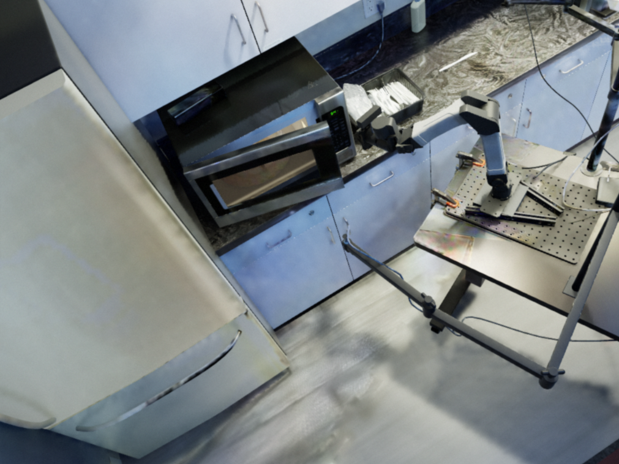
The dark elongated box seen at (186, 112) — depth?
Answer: 1.70 meters
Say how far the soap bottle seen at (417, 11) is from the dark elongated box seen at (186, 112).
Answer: 1.17 meters
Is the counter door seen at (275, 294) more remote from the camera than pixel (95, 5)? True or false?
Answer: True
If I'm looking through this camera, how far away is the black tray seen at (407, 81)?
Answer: 1.99 meters
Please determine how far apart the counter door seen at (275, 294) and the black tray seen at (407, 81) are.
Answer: 1.09 meters
